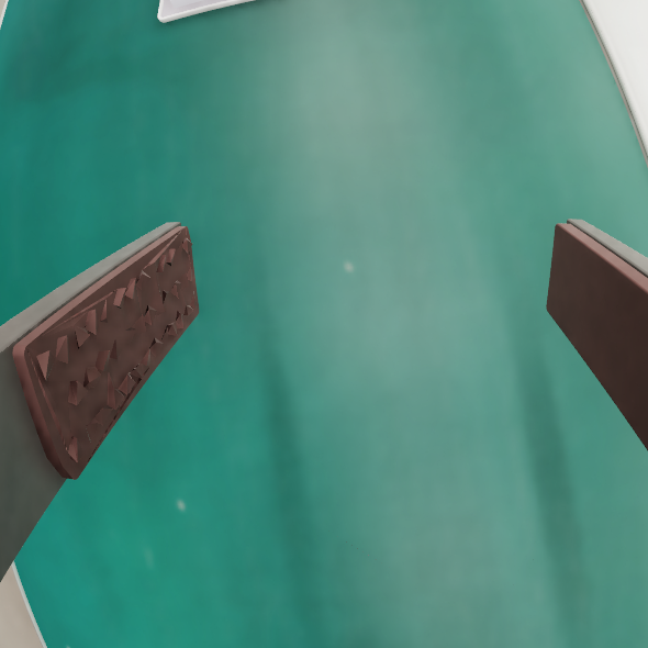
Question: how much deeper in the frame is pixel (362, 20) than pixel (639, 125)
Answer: 2.4 cm

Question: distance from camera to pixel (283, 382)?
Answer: 16.1 cm

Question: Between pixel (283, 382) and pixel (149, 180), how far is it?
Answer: 9.3 cm

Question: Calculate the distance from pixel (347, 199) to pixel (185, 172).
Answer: 6.4 cm

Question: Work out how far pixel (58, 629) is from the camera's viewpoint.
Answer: 17.3 cm

